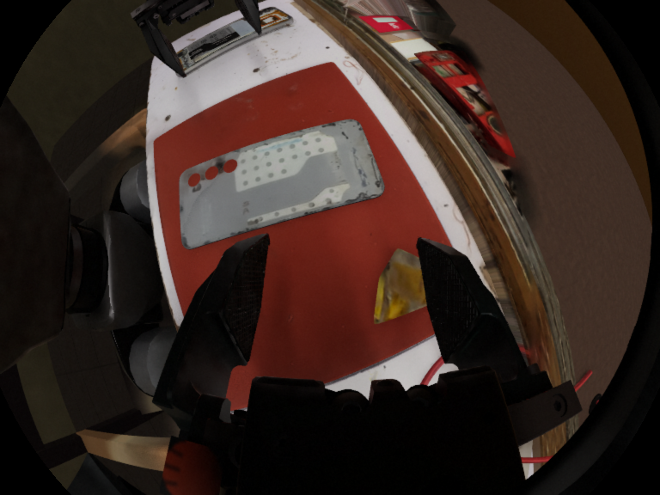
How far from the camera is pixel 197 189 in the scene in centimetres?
17.9

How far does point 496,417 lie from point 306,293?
5.67 inches

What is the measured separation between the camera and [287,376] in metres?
0.150

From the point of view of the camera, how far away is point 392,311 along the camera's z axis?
0.150 meters

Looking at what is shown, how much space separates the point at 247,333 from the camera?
0.073 m

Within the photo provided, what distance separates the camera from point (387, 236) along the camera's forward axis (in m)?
0.165

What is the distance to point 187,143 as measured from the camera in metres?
0.191

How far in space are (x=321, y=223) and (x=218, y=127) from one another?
135 mm

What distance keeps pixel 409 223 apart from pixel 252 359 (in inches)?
5.72

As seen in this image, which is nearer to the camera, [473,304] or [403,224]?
[473,304]

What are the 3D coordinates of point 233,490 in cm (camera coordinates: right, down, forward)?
(-1.4, 3.4, 2.1)

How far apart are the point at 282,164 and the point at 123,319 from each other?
0.724ft

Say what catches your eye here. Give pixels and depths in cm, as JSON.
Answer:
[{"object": "grey phone back cover", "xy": [290, 163], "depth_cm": 17.8}]

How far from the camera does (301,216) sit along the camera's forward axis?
168 mm

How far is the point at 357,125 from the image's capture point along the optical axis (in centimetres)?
18.2

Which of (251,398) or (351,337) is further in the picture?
(351,337)

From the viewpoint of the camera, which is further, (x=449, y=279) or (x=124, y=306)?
(x=124, y=306)

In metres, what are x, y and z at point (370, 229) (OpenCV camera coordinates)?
(0.028, -0.013, 0.166)
